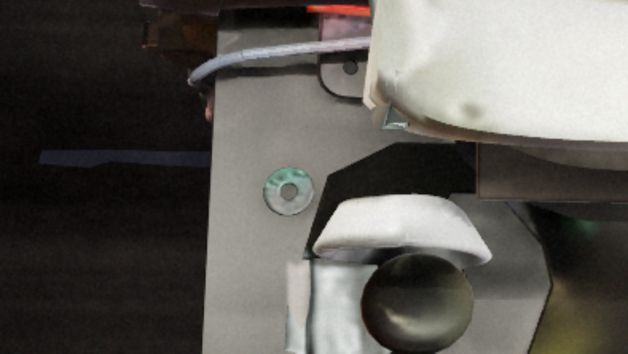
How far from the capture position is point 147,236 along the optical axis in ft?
4.181

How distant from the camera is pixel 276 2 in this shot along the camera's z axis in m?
0.423

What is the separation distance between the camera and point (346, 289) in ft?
1.411

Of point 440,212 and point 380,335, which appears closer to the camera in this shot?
point 440,212

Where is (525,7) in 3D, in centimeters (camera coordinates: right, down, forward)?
(4.8, -3.9, 24.0)

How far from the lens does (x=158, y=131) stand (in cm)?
129.3

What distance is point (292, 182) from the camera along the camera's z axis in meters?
0.438

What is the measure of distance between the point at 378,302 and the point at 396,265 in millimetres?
15

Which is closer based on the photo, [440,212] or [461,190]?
[440,212]

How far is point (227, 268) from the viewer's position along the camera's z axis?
435 millimetres

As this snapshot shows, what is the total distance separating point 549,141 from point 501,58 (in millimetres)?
24

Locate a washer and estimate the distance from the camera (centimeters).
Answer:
(303, 184), 43.9 centimeters

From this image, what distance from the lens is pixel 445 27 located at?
0.238m

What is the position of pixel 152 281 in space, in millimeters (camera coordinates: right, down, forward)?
(-194, 126, 1267)

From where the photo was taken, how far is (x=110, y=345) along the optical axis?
49.36 inches

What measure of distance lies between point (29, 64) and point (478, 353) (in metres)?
0.980

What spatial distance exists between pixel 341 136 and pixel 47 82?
0.919 m

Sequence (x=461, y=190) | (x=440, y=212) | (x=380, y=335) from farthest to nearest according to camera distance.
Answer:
(x=461, y=190) → (x=380, y=335) → (x=440, y=212)
